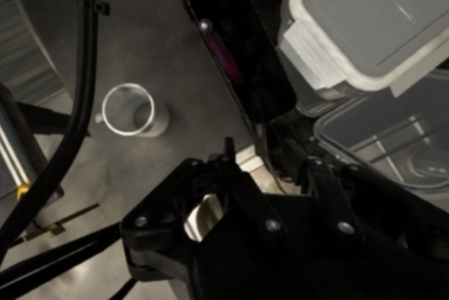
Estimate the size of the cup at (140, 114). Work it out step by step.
True size ≈ 10.4 cm
Endpoints: (105, 97), (166, 128)
Apparent size = √((166 - 105)² + (128 - 97)²) = 68 px
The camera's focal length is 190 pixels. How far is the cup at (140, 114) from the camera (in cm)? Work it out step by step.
Distance = focal length × true size / apparent size = 190 × 10.4 / 68 = 29.1 cm
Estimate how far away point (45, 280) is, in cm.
6.4
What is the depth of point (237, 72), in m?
0.21
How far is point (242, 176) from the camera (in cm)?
9.6
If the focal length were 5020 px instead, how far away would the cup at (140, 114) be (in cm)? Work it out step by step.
Distance = focal length × true size / apparent size = 5020 × 10.4 / 68 = 767.8 cm
